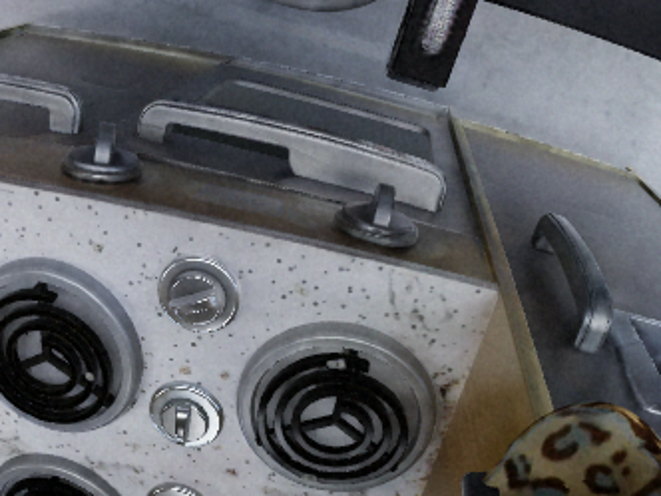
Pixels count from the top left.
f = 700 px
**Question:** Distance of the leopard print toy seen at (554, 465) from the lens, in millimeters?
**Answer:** About 142 mm.

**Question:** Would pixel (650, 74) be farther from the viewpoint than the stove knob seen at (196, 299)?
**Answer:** yes

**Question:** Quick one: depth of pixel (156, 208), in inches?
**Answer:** Looks like 16.6 in.

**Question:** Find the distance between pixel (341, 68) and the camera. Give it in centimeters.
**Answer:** Approximately 93.0 cm.

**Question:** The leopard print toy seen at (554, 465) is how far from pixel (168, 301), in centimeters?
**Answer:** About 32.7 cm apart.

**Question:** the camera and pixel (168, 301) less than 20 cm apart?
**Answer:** no

